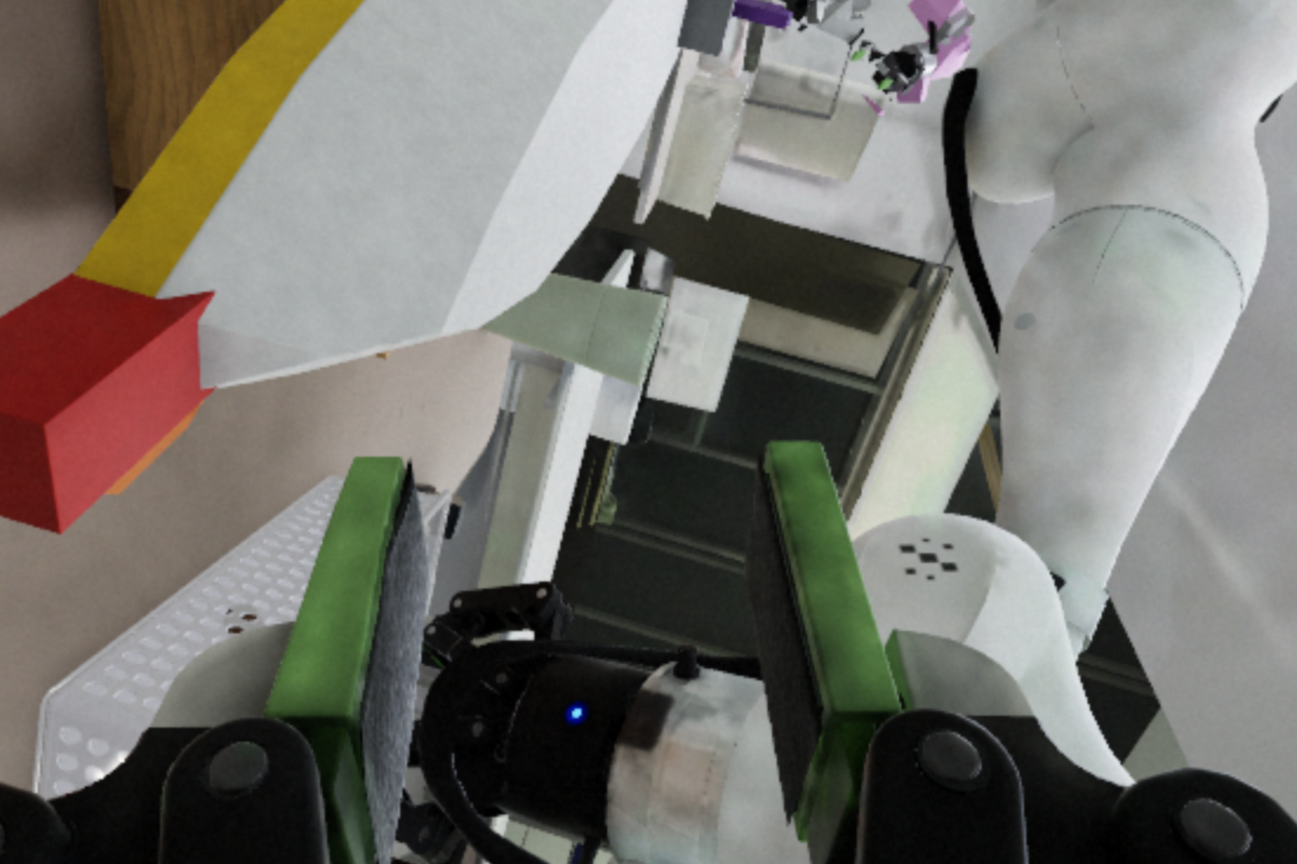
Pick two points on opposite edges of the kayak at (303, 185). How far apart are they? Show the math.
Real size ≈ 6.6 cm
Opposite edges: (208, 89), (450, 334)
Size in the image = sqrt((450 - 208)^2 + (334 - 89)^2) = 344 px
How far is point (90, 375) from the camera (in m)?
0.142
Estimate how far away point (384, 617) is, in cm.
9.8
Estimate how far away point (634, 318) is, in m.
0.866
